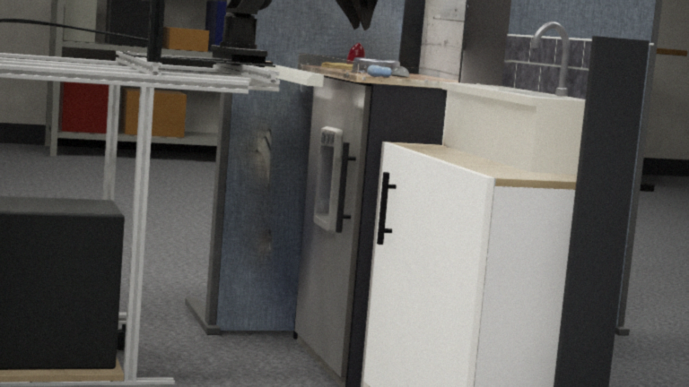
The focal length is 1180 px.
the cupboard door at column 446, row 195 observed depth: 1.87 meters.
the fridge door at column 319, row 260 observed depth: 2.38 meters.
point column 323, row 277 observed depth: 2.35 meters.
point column 675, row 301 observed depth: 3.34 meters.
